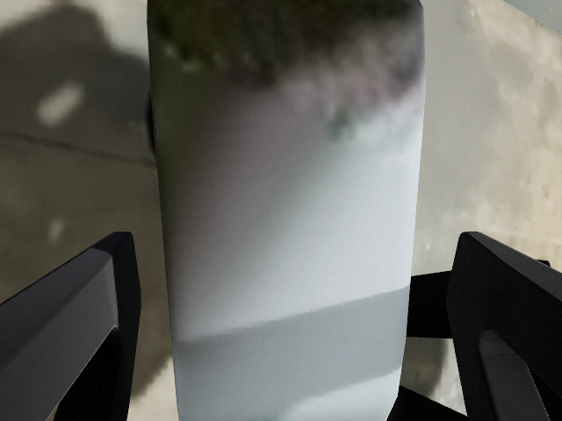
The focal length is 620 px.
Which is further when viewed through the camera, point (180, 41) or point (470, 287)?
point (470, 287)

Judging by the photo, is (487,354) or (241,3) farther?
(487,354)

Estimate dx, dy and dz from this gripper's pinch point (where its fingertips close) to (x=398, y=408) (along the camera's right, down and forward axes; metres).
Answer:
(0.021, 0.030, 0.024)

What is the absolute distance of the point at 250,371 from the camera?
78mm

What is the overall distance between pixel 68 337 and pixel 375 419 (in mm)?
44

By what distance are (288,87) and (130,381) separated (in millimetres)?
51

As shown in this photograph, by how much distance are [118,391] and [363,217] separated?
41mm

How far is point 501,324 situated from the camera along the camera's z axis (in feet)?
0.26

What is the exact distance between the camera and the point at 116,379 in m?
0.08

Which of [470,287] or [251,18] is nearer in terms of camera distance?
[251,18]

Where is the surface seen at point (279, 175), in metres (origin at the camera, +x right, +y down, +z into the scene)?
(0.000, -0.004, 0.069)

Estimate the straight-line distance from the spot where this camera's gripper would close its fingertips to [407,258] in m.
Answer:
0.03

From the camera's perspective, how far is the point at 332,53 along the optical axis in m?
0.07

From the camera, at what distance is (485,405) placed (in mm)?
84

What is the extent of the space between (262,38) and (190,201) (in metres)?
0.02

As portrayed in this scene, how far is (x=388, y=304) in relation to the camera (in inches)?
3.03

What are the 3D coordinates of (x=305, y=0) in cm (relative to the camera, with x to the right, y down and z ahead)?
(0.3, -2.2, 6.6)

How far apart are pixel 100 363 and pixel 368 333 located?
36mm

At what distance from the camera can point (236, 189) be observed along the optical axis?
6.9 centimetres

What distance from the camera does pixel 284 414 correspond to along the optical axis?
0.08 meters

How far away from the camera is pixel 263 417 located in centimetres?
8.2

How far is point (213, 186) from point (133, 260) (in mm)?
30

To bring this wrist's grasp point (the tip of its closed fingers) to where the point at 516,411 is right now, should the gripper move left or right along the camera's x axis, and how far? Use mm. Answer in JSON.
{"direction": "right", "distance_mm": 28}

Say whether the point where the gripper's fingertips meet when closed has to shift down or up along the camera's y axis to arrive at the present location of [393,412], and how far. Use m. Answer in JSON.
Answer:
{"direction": "down", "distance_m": 0.031}

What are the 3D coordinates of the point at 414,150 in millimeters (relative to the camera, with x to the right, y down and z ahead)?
(15, -7, 70)
